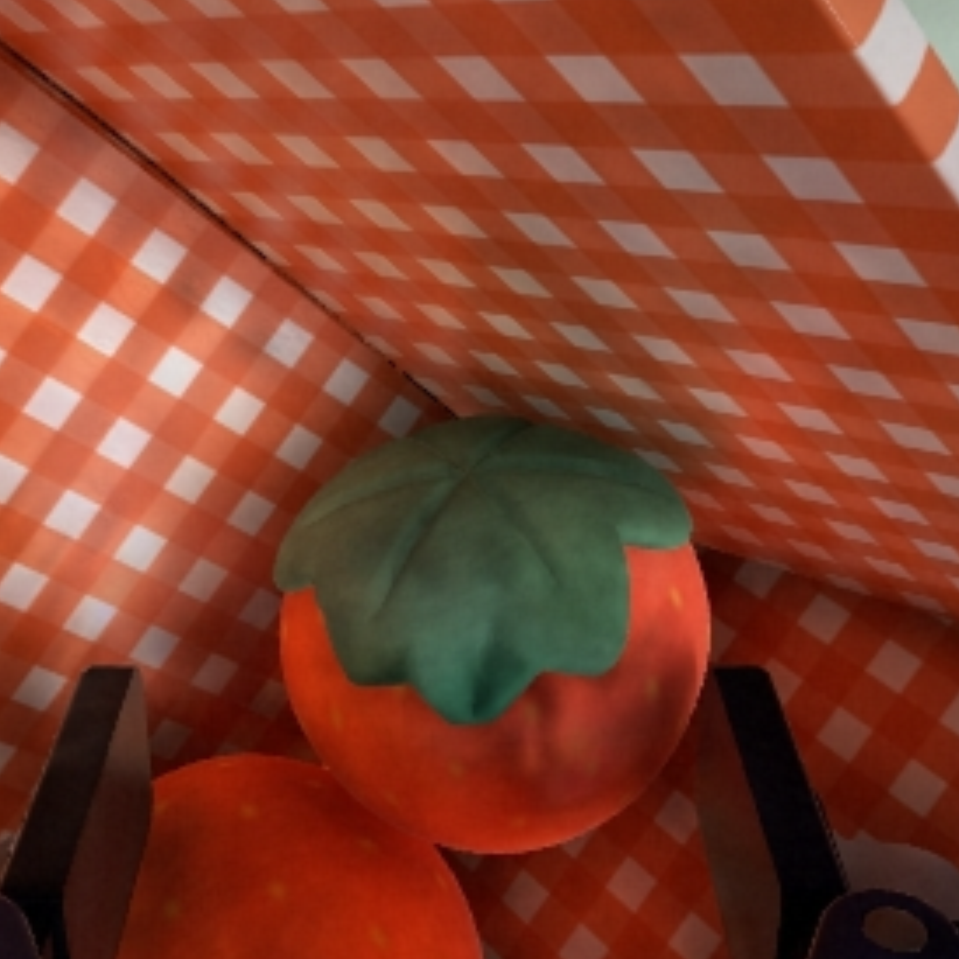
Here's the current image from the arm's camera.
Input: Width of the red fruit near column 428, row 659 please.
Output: approximately 5.0 cm
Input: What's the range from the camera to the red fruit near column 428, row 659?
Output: approximately 15.0 cm
